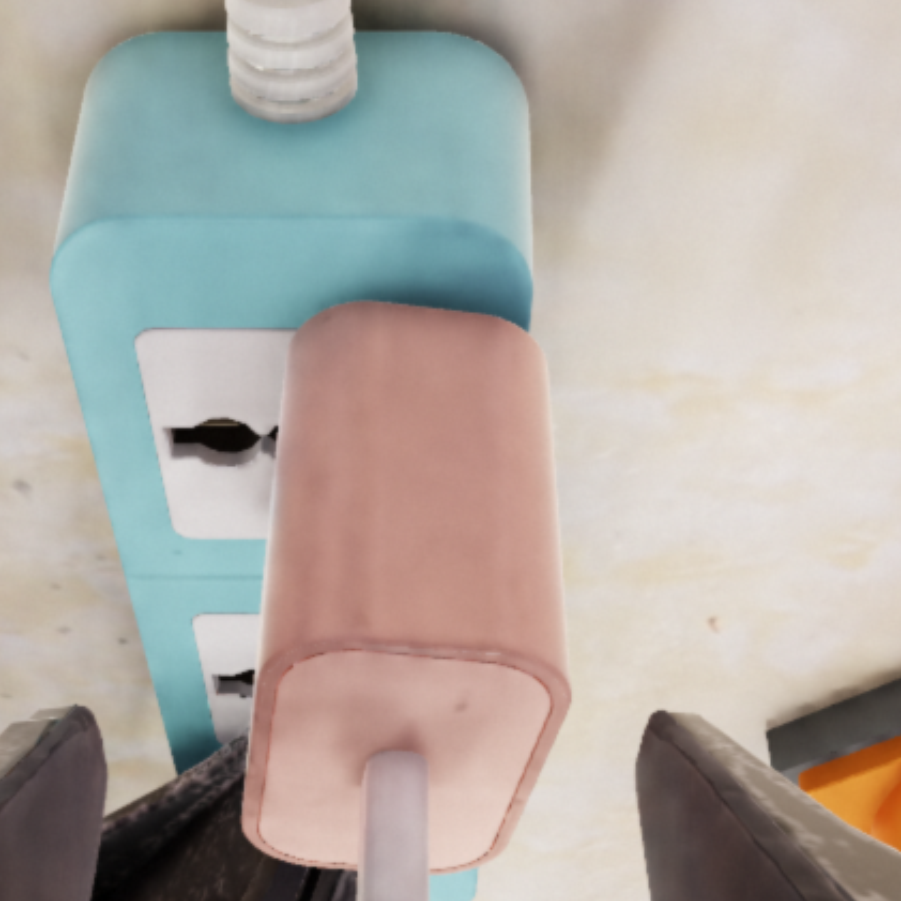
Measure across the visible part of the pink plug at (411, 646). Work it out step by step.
True span: about 2.7 cm
Opposite edges: (259, 633), (569, 661)
Span in pixels = sqrt((569 - 259)^2 + (661 - 633)^2) = 311 px
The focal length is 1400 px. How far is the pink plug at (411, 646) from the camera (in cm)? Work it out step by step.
Distance = focal length * true span / span in pixels = 1400 * 2.7 / 311 = 12.2 cm
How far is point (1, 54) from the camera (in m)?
0.155
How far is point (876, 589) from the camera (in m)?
0.231
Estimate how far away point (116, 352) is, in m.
0.148
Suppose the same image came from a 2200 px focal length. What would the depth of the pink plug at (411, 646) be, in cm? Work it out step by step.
Distance = focal length * true span / span in pixels = 2200 * 2.7 / 311 = 19.1 cm
